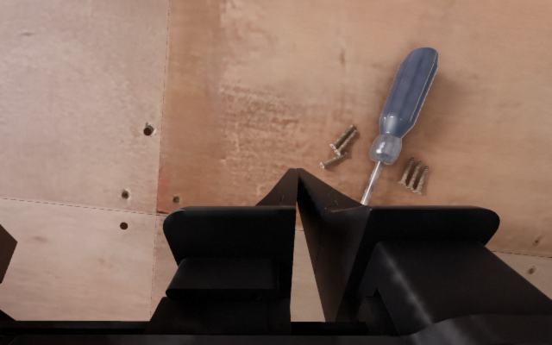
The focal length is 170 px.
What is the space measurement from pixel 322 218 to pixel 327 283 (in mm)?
23

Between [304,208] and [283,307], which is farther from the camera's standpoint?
[304,208]

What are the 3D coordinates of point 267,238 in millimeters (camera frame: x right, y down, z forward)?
(-2, 15, 39)

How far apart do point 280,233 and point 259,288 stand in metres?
0.01

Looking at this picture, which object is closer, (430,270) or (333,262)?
(430,270)

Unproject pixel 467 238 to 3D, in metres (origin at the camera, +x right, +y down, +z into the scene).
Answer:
(0.043, 0.015, 0.039)

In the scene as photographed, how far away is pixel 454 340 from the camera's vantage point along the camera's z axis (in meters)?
0.02

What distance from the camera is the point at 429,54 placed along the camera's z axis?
13.8 cm

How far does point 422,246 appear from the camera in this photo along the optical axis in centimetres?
3.8

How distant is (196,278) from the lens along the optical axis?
3.8 centimetres

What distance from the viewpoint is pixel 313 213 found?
0.07m

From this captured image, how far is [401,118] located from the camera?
5.61 inches

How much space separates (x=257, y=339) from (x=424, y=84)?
19.1 cm

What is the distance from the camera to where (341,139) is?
0.538 ft

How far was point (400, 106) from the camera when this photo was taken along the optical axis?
143 mm

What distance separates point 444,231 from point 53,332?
8.9 cm
